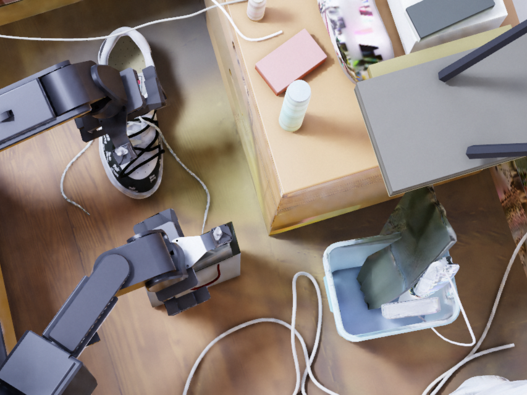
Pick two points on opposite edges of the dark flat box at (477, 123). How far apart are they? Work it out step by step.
Actual span ≈ 15.4 cm
Opposite edges: (455, 53), (492, 166)
Span in the image = √((492 − 455)² + (166 − 53)²) = 119 px
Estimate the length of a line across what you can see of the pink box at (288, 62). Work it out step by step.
Actual span ≈ 8.7 cm
Opposite edges: (265, 80), (316, 43)
Span in the image = √((316 − 265)² + (80 − 43)²) = 63 px
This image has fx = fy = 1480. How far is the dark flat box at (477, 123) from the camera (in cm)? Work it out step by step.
Distance from the camera = focal length × actual span ÷ span in the image = 1480 × 15.4 ÷ 119 = 191.5 cm
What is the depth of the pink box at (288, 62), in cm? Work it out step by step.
Distance from the camera = focal length × actual span ÷ span in the image = 1480 × 8.7 ÷ 63 = 204.4 cm
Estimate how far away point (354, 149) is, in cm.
199.7
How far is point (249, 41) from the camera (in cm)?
202.1
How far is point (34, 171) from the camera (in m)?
2.447
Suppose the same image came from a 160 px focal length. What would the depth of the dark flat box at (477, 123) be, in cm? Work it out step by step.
Distance from the camera = focal length × actual span ÷ span in the image = 160 × 15.4 ÷ 119 = 20.7 cm
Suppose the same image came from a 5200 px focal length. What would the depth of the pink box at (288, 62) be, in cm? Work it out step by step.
Distance from the camera = focal length × actual span ÷ span in the image = 5200 × 8.7 ÷ 63 = 718.1 cm
